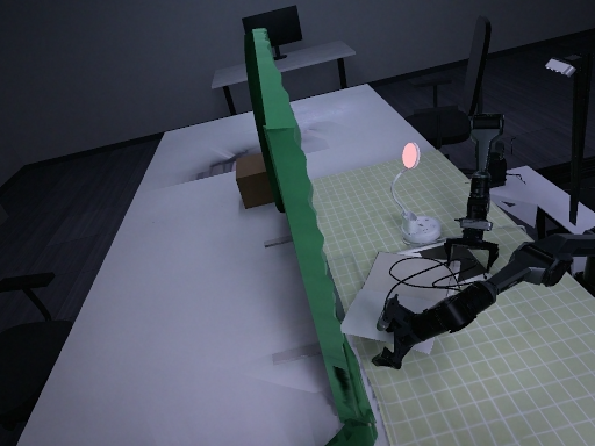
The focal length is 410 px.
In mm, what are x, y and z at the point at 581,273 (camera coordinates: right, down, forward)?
(797, 142, 1139)

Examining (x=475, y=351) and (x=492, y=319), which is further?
(x=492, y=319)

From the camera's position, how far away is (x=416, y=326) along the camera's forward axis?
2.913 ft

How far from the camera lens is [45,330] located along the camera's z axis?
6.086 ft

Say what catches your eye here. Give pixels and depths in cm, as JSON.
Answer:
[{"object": "white electrical appliance", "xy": [427, 224], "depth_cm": 143.3}, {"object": "green backdrop cloth", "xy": [269, 84], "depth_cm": 73.2}]

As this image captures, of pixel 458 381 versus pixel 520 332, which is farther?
pixel 520 332

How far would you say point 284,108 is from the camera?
0.604m

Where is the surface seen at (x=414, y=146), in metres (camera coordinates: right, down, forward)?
(0.360, -0.234, 1.251)

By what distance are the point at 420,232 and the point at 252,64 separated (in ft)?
2.927

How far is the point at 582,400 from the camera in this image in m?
0.871

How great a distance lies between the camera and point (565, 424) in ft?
2.751

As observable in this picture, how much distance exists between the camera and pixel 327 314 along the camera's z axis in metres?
0.731

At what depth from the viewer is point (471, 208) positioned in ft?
4.191

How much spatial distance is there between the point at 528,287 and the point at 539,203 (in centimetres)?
45.6

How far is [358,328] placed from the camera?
42.39 inches

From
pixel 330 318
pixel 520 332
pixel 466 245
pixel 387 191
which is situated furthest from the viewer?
pixel 387 191

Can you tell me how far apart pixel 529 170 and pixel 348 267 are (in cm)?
89.2

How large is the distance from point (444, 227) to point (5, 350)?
1.934 m
